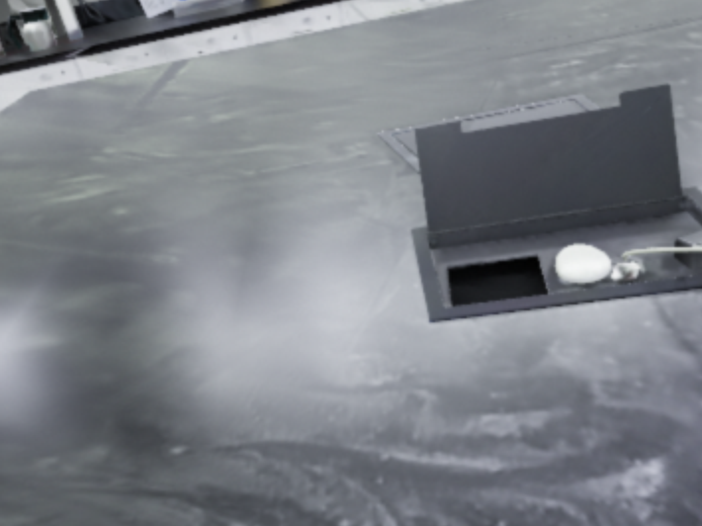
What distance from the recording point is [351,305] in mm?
456

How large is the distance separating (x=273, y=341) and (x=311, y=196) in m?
0.230

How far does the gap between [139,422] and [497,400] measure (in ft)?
0.721

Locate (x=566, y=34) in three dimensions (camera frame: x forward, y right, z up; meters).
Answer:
(0.964, 0.318, 0.341)

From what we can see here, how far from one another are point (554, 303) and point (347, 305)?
0.141 meters

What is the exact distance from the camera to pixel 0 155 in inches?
37.70

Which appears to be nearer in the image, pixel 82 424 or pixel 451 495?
pixel 451 495

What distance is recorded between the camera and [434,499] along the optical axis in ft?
1.006

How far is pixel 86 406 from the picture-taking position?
0.402 meters

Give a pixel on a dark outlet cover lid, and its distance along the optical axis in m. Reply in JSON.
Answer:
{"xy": [457, 192], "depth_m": 0.520}

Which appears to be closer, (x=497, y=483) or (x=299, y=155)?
(x=497, y=483)

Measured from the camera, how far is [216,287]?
1.660ft

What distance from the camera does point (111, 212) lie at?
679 mm

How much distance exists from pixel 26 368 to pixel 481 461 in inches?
13.34

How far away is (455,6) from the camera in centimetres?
128.0

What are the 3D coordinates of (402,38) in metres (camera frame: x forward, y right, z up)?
(1.134, 0.088, 0.404)

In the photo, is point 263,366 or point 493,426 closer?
point 493,426

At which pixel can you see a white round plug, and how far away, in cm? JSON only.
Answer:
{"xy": [594, 263], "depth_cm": 45.4}

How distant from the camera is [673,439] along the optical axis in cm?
31.9
